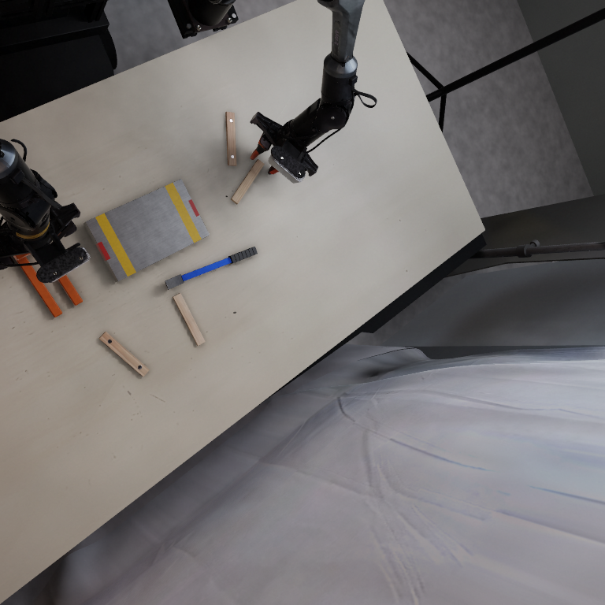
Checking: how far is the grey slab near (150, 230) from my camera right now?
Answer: Around 1.115 m.
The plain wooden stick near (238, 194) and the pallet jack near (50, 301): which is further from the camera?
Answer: I'd go with the plain wooden stick.
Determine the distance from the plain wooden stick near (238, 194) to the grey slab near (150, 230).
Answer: 0.205 m or so.
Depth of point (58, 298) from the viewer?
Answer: Depth: 1.057 m.
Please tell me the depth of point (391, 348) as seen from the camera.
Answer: Around 1.834 m.
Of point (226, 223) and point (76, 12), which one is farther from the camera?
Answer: It would be point (76, 12).
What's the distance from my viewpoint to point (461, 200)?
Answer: The depth is 1.529 m.
